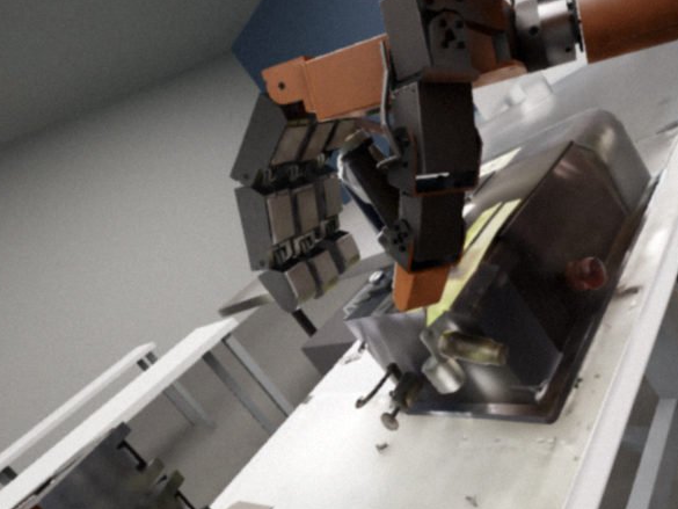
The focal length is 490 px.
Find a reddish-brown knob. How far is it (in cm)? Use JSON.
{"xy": [589, 270], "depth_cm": 49.6}
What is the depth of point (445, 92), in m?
0.234
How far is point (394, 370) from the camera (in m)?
0.551
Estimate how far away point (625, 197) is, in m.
0.661
